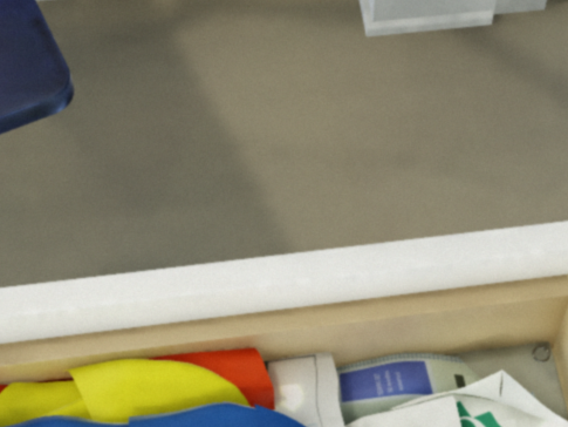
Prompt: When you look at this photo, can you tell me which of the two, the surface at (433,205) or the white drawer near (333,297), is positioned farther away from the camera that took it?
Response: The surface at (433,205).

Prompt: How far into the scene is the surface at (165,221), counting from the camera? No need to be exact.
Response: Approx. 6 feet.

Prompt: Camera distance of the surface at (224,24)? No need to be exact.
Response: Approx. 6 feet.

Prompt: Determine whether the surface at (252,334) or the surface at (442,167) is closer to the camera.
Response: The surface at (252,334).

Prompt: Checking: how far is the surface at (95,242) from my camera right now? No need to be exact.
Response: Approx. 6 feet.

